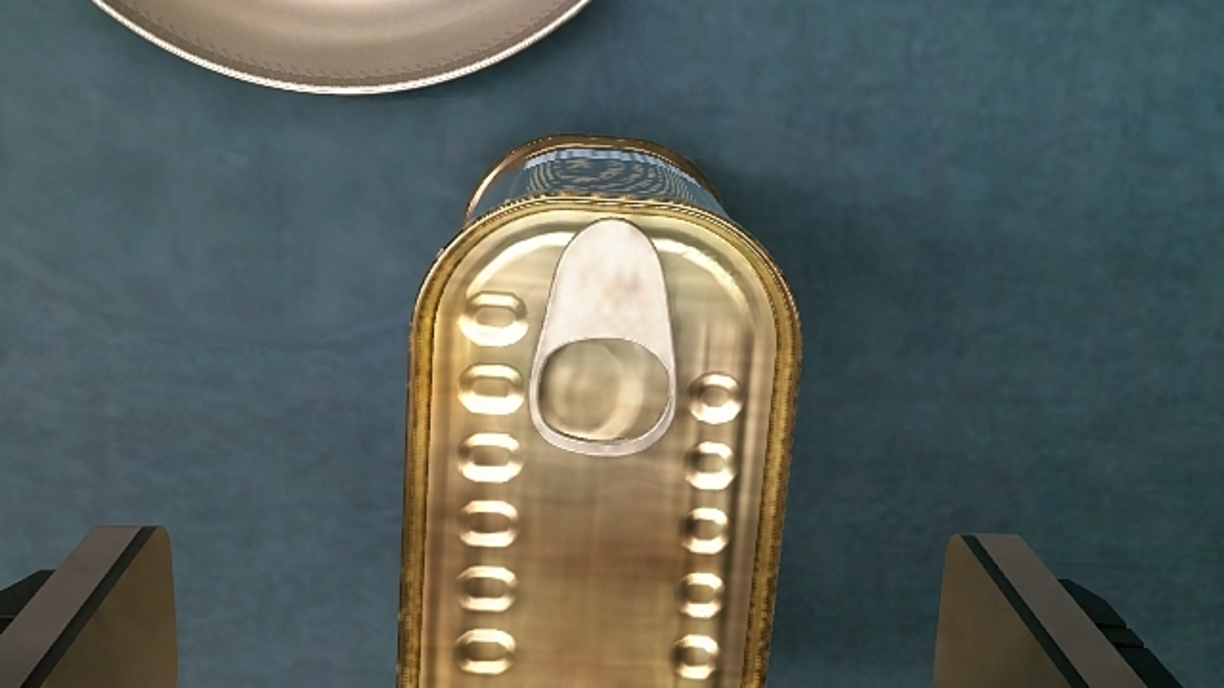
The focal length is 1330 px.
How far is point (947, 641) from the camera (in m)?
0.147
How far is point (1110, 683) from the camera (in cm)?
11.3
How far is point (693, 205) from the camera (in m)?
0.176
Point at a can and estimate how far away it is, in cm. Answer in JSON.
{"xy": [603, 268], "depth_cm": 18.0}
